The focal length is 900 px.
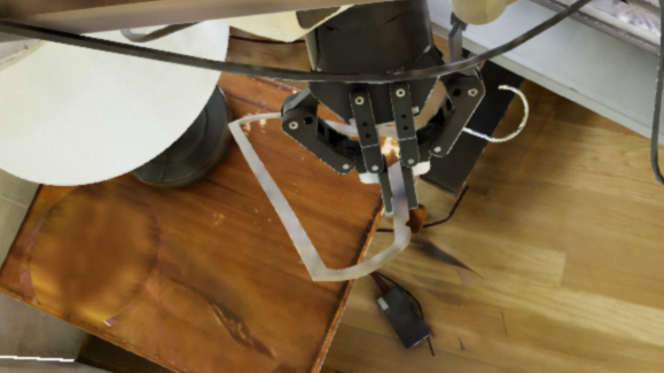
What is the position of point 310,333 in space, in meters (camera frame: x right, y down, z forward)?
(-0.025, 0.170, 1.045)

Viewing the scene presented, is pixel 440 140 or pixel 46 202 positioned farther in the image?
pixel 46 202

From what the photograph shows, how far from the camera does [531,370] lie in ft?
4.89

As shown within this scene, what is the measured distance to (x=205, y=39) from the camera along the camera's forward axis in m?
0.78

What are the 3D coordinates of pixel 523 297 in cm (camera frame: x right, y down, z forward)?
(32.2, 18.7, 151.6)

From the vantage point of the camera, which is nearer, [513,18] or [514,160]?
[513,18]

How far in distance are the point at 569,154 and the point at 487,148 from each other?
0.457 ft

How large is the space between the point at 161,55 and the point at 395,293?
115.3 cm

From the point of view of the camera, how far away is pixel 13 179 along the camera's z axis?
1.25m

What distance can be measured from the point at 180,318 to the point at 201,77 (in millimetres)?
384

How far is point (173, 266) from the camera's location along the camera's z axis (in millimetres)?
1087

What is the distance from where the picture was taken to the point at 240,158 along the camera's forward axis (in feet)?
3.62

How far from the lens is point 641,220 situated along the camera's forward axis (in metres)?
1.51

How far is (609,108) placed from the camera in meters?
0.75

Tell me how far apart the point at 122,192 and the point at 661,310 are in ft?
2.95

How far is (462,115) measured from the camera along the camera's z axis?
56.8 centimetres

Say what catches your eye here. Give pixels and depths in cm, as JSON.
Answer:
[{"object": "adapter", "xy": [392, 304], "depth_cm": 151.7}, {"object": "curved flat bar", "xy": [299, 239], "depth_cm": 56.8}]
